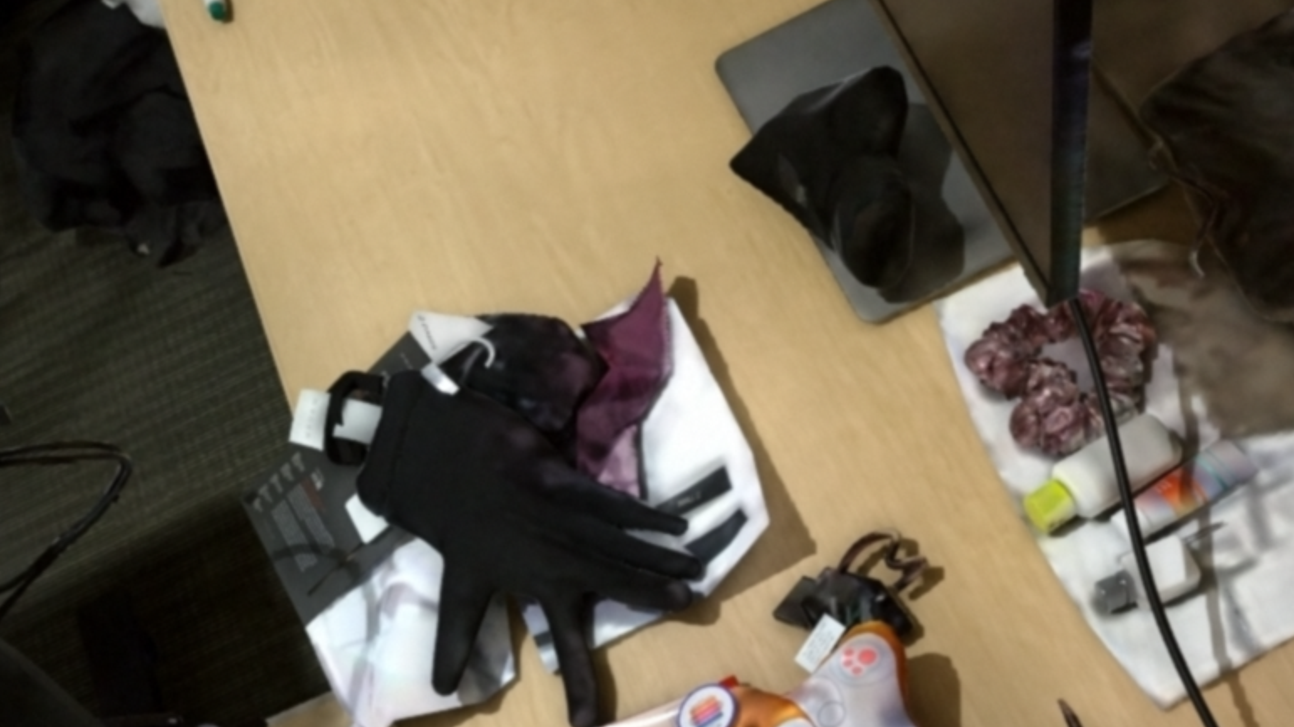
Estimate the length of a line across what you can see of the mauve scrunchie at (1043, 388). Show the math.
Real size ≈ 9.1 cm
Opposite edges: (1008, 315), (1063, 453)
Apparent size = √((1063 − 1008)² + (453 − 315)²) = 149 px
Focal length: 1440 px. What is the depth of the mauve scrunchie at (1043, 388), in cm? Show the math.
Depth = focal length × real size / apparent size = 1440 × 9.1 / 149 = 87.9 cm
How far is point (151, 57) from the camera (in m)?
1.912
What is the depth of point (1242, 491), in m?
0.786
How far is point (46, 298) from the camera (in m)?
2.078
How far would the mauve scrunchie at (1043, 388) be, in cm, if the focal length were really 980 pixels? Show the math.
Depth = focal length × real size / apparent size = 980 × 9.1 / 149 = 59.9 cm
